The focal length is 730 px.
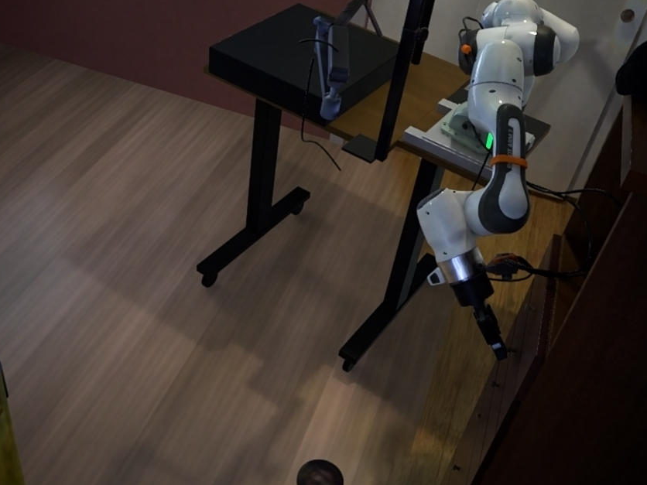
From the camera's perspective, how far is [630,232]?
1.028 metres

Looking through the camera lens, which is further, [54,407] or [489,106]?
[54,407]

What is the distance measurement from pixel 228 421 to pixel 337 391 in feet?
1.274

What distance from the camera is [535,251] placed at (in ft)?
10.466

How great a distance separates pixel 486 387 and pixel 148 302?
1381mm

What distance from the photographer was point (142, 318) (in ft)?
8.566

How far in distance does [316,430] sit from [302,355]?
12.26 inches

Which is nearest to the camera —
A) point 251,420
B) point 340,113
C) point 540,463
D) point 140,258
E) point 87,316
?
point 540,463

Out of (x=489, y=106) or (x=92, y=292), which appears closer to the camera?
(x=489, y=106)

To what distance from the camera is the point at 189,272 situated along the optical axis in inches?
110.81

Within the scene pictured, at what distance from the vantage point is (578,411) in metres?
1.268

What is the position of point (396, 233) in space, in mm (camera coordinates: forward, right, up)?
(3160, 315, 40)

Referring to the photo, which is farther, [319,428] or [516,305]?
[516,305]

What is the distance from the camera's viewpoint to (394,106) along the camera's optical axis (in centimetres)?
192.7

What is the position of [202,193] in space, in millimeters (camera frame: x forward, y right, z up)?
(3187, -528, 212)

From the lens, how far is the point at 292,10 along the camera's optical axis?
2.496 m

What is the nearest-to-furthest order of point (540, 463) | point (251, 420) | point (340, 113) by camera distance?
point (540, 463), point (340, 113), point (251, 420)

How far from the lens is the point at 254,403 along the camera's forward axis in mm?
2401

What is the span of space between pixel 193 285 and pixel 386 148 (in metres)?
1.087

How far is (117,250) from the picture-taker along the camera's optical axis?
2854 mm

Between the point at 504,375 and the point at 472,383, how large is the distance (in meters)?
1.101

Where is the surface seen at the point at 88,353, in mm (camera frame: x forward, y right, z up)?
(2461, -794, -377)

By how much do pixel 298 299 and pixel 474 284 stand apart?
1.403 meters
